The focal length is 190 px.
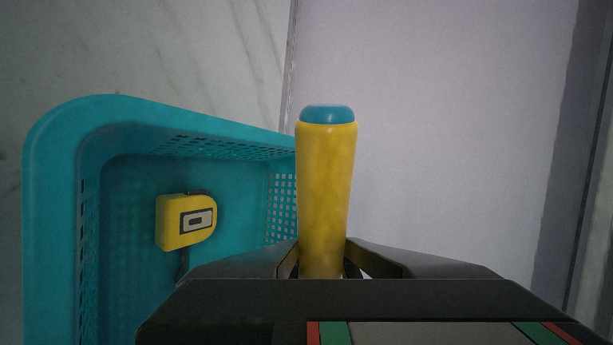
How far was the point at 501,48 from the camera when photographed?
0.706 ft

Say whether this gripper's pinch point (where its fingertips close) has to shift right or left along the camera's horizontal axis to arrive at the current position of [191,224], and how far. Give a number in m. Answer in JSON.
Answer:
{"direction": "left", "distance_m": 0.133}

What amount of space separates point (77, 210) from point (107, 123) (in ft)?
0.151

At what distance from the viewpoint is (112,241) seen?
0.178 meters

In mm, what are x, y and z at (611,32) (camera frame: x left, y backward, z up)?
(-270, -167, 124)

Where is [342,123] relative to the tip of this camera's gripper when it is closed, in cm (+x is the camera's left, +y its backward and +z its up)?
(-0.5, 4.9, 6.1)

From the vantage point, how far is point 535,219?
0.199 m

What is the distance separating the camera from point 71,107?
0.088 metres

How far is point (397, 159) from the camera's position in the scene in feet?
0.903

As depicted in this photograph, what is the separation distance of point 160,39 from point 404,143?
0.314 m

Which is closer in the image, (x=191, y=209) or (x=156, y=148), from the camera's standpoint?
(x=156, y=148)

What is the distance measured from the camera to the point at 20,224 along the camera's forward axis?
0.138 metres

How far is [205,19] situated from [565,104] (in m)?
0.398

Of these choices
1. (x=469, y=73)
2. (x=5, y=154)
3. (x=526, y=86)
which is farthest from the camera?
(x=469, y=73)

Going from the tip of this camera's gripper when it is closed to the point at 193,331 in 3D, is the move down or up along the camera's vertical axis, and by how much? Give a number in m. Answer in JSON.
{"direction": "up", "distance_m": 0.022}

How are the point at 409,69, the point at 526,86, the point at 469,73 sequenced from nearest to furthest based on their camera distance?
the point at 526,86 → the point at 469,73 → the point at 409,69

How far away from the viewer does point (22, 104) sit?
0.133m

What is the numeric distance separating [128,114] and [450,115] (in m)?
0.317

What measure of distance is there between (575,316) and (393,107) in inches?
10.69

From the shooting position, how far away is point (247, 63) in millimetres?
275

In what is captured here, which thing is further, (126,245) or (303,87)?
(303,87)

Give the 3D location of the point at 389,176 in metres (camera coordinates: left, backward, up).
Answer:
(-0.124, -0.280, -0.005)

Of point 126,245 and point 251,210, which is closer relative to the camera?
point 126,245

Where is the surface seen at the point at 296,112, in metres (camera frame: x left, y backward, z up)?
(0.020, -0.381, 0.122)

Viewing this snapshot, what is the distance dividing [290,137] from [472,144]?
0.723ft

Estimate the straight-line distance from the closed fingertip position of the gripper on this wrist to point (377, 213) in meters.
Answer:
0.205

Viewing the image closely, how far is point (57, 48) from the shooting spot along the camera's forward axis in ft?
0.466
